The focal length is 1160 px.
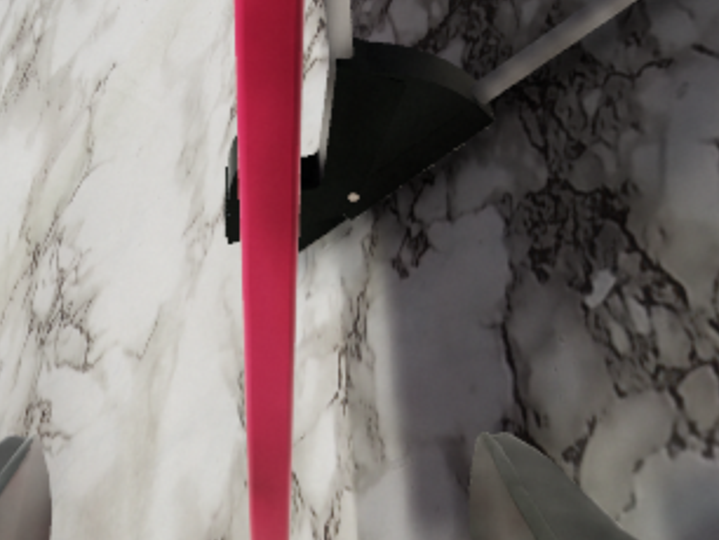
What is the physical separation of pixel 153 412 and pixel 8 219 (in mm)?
170

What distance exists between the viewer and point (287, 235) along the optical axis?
0.13m

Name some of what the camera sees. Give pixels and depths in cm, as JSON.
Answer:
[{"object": "folding whiteboard stand", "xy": [372, 111], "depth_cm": 27.5}]

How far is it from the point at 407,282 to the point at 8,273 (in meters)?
0.22

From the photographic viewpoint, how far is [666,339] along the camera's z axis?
0.22m

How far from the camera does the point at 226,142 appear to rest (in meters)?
0.37

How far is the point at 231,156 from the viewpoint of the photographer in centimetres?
29.3

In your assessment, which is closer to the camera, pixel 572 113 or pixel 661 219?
pixel 661 219

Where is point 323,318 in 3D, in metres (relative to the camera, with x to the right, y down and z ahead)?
(-0.009, 0.012, 0.295)

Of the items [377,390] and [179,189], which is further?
[179,189]

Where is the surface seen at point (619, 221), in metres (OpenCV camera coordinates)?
(0.054, -0.010, 0.242)

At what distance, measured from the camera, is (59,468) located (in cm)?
34.9

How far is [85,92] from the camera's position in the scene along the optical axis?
0.47 meters

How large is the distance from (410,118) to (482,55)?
34 millimetres

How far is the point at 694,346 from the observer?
0.22 meters

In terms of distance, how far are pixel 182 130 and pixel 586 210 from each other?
0.604 feet

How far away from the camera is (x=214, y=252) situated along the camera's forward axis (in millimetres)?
344

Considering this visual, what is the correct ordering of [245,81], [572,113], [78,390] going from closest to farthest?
[245,81], [572,113], [78,390]
